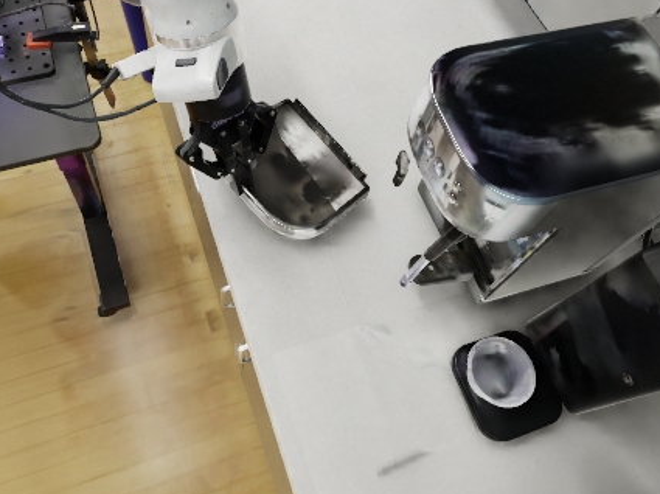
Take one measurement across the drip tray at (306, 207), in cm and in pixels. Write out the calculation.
Physical size: about 14.9 cm
Endpoints: (251, 213), (333, 138)
Apparent size = sqrt((333 - 251)^2 + (213 - 138)^2) = 111 px
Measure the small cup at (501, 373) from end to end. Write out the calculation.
Physical size: about 7.5 cm
Endpoints: (501, 337), (501, 406)
Apparent size = 406 - 337 = 69 px
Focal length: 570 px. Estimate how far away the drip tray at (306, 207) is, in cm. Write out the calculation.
Distance = focal length * physical size / apparent size = 570 * 14.9 / 111 = 76.5 cm
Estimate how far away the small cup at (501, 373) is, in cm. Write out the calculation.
Distance = focal length * physical size / apparent size = 570 * 7.5 / 69 = 62.0 cm
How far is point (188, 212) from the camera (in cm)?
168.9
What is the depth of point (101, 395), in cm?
143.2
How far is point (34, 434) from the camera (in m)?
1.378
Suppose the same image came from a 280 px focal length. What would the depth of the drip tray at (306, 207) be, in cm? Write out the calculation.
Distance = focal length * physical size / apparent size = 280 * 14.9 / 111 = 37.6 cm
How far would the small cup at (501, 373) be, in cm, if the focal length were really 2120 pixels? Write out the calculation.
Distance = focal length * physical size / apparent size = 2120 * 7.5 / 69 = 230.4 cm
